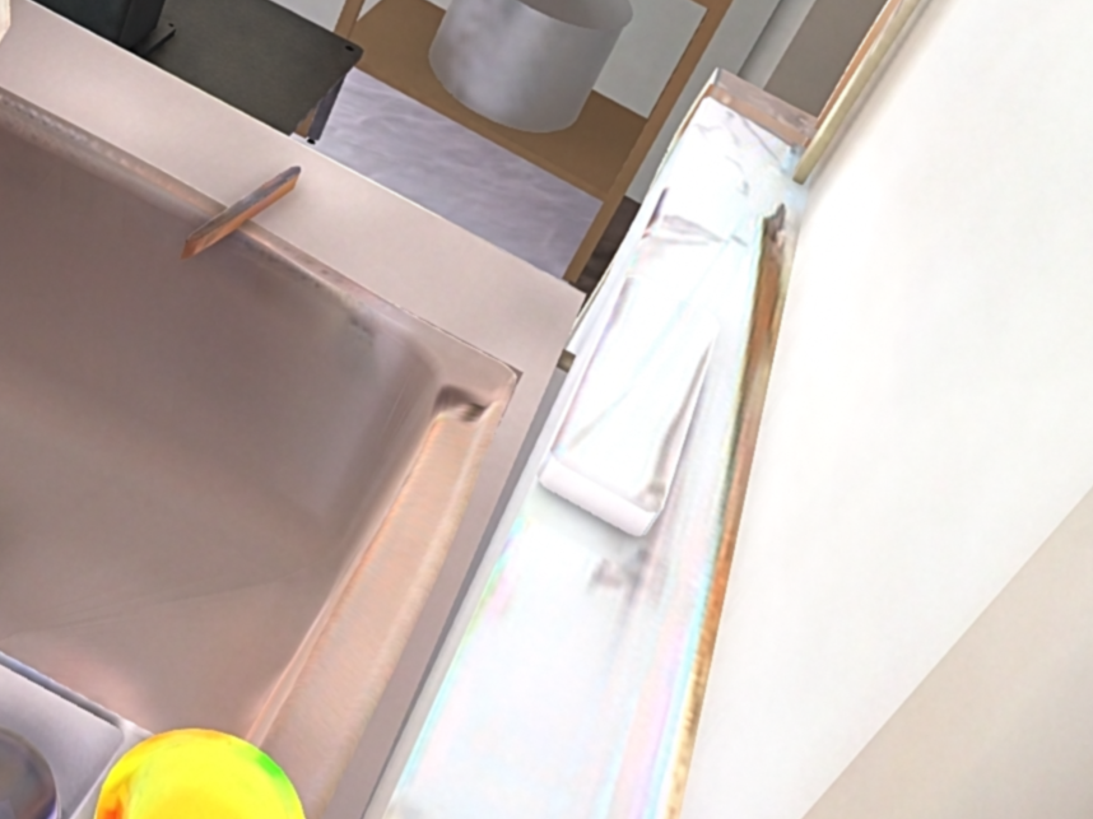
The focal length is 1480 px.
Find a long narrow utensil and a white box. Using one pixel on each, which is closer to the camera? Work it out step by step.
Long narrow utensil: at (205, 235), depth ≈ 75.5 cm
White box: at (610, 465), depth ≈ 63.8 cm
Comparison: 63.8 < 75.5
Closer: white box
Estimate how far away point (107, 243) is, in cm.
80.4
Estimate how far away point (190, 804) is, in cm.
47.1
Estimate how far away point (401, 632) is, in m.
0.61
